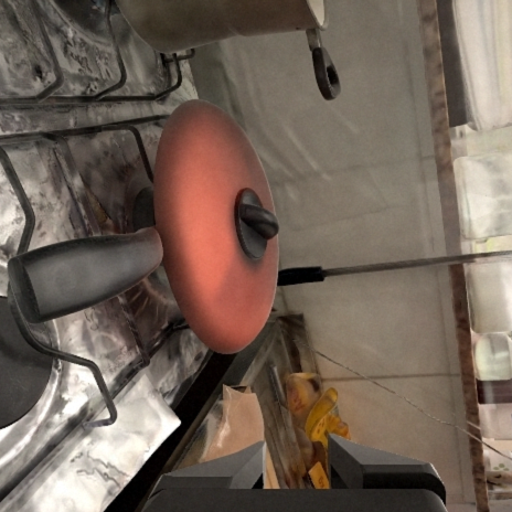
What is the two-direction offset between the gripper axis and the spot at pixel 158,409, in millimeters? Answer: Move 118 mm to the left and 64 mm down.
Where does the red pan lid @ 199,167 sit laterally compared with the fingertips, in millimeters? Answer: 74 mm to the left.
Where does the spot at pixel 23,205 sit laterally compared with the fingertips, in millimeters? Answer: 150 mm to the left.
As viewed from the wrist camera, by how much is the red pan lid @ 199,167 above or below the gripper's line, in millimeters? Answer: Just 136 mm up.
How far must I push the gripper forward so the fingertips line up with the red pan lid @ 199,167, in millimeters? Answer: 162 mm or so.
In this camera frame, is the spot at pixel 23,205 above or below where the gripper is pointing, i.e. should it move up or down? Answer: Up, in the image.
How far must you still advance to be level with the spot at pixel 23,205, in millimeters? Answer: 68 mm.
